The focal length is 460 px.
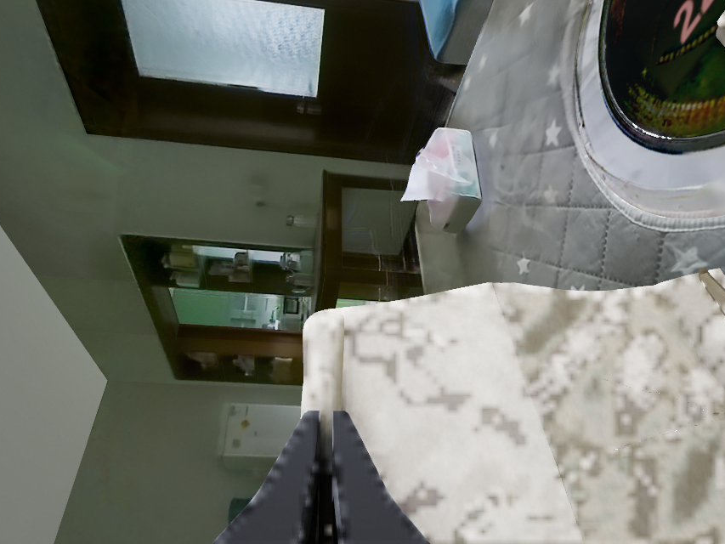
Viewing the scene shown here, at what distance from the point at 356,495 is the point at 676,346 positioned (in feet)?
0.390

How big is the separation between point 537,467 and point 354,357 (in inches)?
1.93

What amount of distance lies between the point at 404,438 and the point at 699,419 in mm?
79

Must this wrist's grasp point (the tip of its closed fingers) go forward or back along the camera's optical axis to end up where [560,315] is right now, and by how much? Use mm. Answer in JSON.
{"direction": "forward", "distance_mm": 31}

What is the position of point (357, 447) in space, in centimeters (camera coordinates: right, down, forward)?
(-0.1, 3.1, 8.2)

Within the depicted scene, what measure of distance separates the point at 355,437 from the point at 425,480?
0.094 ft

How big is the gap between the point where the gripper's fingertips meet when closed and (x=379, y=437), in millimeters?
14

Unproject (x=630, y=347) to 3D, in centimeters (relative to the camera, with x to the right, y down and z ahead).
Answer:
(7.7, 2.2, 13.5)

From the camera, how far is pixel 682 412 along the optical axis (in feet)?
0.404

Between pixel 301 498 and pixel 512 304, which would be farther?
pixel 512 304

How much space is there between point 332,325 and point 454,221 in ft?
1.617

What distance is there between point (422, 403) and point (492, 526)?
29 mm

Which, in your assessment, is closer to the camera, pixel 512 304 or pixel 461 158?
pixel 512 304

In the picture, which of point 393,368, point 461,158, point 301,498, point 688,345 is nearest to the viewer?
point 301,498

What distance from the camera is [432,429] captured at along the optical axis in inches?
4.33

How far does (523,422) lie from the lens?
11.0 cm

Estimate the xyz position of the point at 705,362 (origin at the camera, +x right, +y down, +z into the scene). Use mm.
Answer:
(100, 26, 138)

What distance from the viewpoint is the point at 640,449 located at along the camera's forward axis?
0.114m

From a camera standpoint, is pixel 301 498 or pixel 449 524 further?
pixel 449 524

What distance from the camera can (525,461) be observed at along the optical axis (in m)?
0.105

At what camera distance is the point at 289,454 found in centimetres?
7.8

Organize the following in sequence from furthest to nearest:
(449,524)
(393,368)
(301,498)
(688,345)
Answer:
(688,345), (393,368), (449,524), (301,498)

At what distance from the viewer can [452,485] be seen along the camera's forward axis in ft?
0.338

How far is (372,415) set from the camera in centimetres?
11.2

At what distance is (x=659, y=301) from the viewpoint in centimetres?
14.9

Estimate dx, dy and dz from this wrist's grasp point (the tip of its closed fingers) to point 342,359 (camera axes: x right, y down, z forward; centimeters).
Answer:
(0.3, -1.4, 1.5)

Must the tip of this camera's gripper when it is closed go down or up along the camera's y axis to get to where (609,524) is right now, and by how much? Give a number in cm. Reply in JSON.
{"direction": "down", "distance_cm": 1.8}
